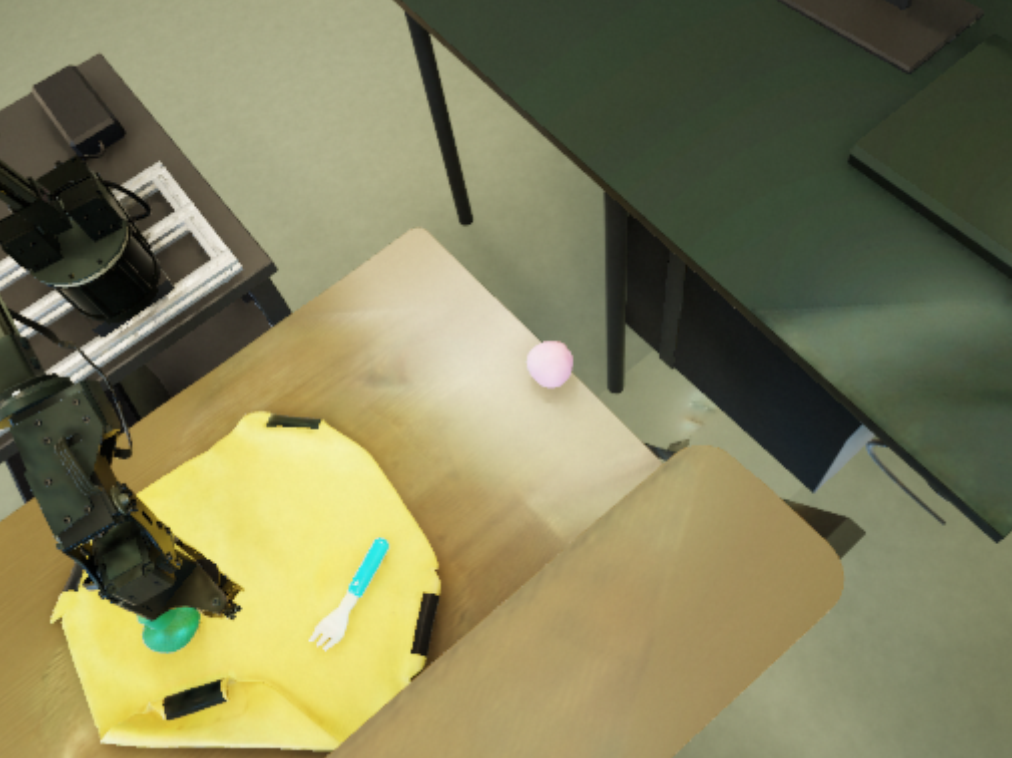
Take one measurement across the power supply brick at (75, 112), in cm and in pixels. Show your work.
Real size: about 6.4 cm
Endpoints: (56, 127), (100, 96)
Apparent size = sqrt((100 - 56)^2 + (127 - 96)^2) = 54 px
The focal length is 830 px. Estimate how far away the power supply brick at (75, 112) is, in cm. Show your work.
Distance = focal length * real size / apparent size = 830 * 6.4 / 54 = 98.4 cm
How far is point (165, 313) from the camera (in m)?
0.863
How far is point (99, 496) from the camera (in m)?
0.480
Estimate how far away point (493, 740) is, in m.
0.510
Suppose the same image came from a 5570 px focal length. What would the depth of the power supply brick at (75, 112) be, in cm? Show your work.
Distance = focal length * real size / apparent size = 5570 * 6.4 / 54 = 660.1 cm
